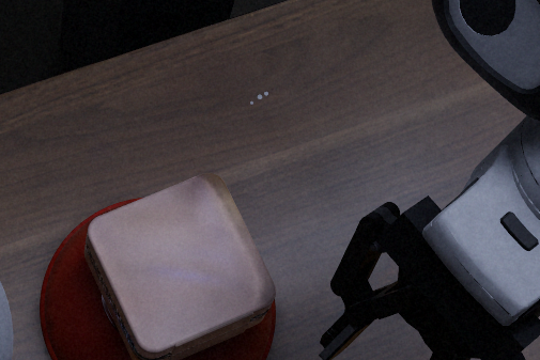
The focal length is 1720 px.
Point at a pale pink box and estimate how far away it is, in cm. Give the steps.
Position in the image: (195, 280)
Edge pixels: (145, 197), (213, 344)
Apparent span = sqrt((213 - 145)**2 + (344 - 197)**2) = 162 px
True span ~ 10.6 cm
Depth = focal length * true span / apparent span = 1720 * 10.6 / 162 = 112.5 cm
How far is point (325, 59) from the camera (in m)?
1.268
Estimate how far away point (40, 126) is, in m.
1.238
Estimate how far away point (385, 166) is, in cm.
124.8
